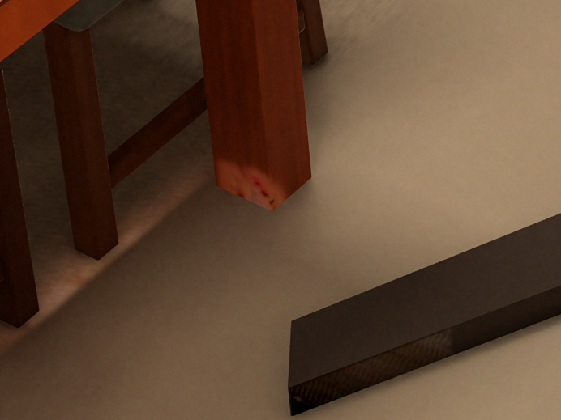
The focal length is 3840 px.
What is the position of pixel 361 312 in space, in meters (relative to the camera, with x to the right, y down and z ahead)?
(0.083, 0.106, 3.937)

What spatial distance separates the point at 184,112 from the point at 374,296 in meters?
0.33

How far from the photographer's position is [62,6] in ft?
11.24

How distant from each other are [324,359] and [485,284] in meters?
0.20

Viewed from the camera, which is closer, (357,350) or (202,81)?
(357,350)

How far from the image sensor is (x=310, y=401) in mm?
3884

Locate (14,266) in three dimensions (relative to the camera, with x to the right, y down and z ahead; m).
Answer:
(-0.275, 0.059, 3.970)

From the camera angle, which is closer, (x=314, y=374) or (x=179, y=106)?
(x=314, y=374)

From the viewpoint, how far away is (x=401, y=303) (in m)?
3.94

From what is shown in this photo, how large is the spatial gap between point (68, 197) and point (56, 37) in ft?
0.72

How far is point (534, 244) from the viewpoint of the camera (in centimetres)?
399.8

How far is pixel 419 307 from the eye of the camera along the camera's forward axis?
393.7 centimetres

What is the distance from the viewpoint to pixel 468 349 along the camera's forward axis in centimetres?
394.1

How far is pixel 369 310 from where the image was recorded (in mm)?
3939

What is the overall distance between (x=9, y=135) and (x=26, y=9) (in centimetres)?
50.8

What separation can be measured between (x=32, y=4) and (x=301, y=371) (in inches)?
25.39

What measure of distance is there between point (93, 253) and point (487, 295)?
0.44m

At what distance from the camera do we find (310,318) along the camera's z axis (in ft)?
12.91

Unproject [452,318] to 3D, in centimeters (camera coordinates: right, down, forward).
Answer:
(17.6, 11.1, 392.0)

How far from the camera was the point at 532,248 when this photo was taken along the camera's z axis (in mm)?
3995

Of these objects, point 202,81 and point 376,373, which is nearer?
point 376,373
